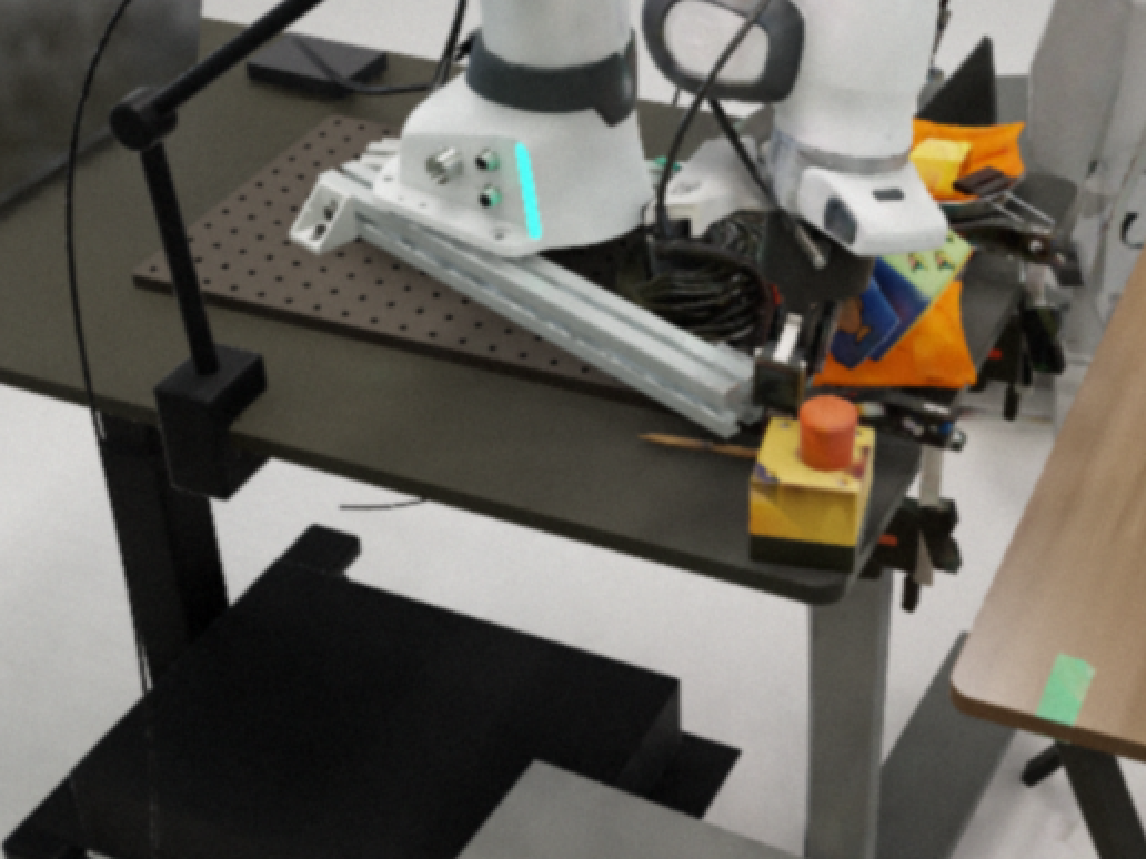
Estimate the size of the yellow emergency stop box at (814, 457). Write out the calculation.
True size: about 11.3 cm
Edge pixels: (801, 567), (822, 395)
Apparent size = sqrt((822 - 801)^2 + (567 - 395)^2) = 173 px
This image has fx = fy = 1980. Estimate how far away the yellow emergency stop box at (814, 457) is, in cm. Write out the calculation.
Distance = focal length * true size / apparent size = 1980 * 11.3 / 173 = 129.3 cm
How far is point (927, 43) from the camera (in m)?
1.190
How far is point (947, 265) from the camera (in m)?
1.404
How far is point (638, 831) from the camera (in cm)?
179.5
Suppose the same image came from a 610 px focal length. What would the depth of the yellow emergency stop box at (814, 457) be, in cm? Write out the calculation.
Distance = focal length * true size / apparent size = 610 * 11.3 / 173 = 39.8 cm
